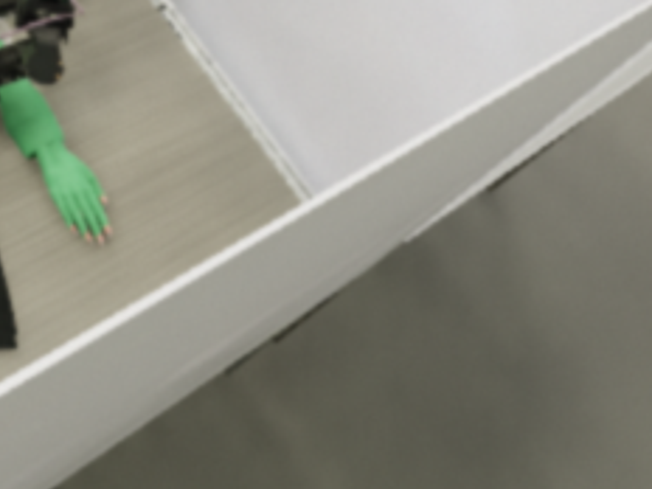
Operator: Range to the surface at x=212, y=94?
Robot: approx. 177 cm
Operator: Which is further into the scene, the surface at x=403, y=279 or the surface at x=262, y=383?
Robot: the surface at x=403, y=279
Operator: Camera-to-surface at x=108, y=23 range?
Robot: approx. 173 cm
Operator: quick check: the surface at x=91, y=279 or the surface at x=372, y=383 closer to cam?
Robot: the surface at x=91, y=279
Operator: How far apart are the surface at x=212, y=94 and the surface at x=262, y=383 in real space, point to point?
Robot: approx. 93 cm
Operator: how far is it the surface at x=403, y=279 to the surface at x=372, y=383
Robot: approx. 38 cm
